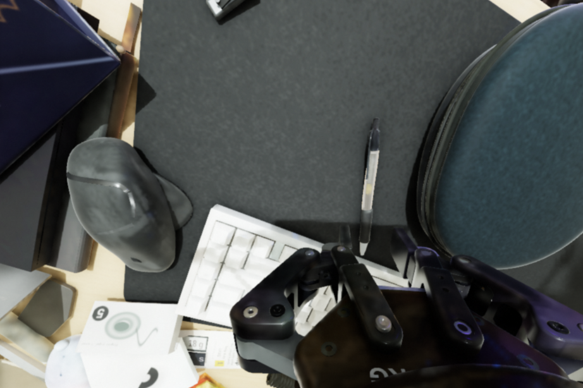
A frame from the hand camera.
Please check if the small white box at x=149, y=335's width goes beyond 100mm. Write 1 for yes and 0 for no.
0
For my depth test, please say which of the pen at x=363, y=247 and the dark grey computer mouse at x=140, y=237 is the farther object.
the pen
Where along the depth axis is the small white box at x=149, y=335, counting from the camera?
221mm
